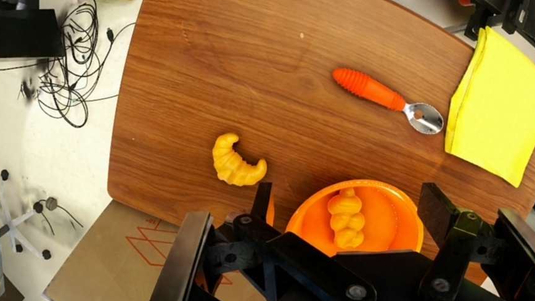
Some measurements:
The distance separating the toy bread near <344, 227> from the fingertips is 6.3 inches.
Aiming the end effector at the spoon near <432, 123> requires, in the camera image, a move up.
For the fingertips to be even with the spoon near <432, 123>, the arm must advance 5.6 inches.
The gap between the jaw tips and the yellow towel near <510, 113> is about 10.7 inches.
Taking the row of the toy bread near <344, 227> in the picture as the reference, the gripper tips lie above it.
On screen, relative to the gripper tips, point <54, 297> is lower.
